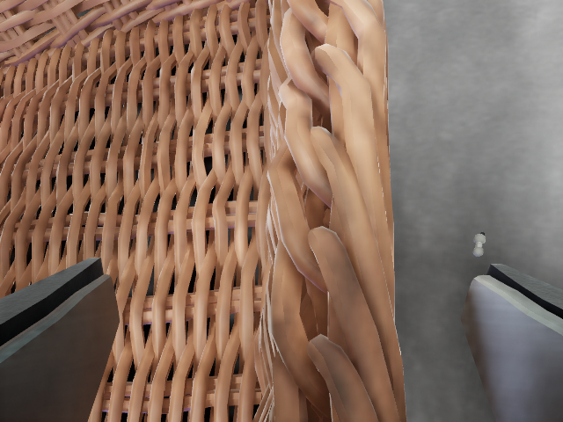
**Question:** How do I reposition the tool tip sideways and up or down so it's aimed at the surface at (x=75, y=17) in centimeters? Return JSON. Count right and down as positive.
**Answer:** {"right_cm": -6.6, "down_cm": -3.3}

**Question:** Which direction, left or right, aligns the end effector with the surface at (x=91, y=186)? Return JSON.
**Answer:** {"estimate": "left"}

**Question:** For this image, determine the depth of the surface at (x=481, y=134). Measure in centimeters. Return JSON.
**Answer:** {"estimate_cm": 13.1}

**Question:** Which direction, up or down in its own view, must the hand go to point right at the surface at (x=481, y=134)? Return JSON.
**Answer:** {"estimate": "up"}

**Question:** How far is the surface at (x=481, y=134) displaced sideways from the gripper fingers in centimeters? Return JSON. Positive means right.
**Answer:** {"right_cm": 4.5}

**Question:** Moving forward 20 centimeters along where it's aimed, does the hand stay short of the surface at (x=75, y=17)? Return JSON.
**Answer:** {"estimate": false}

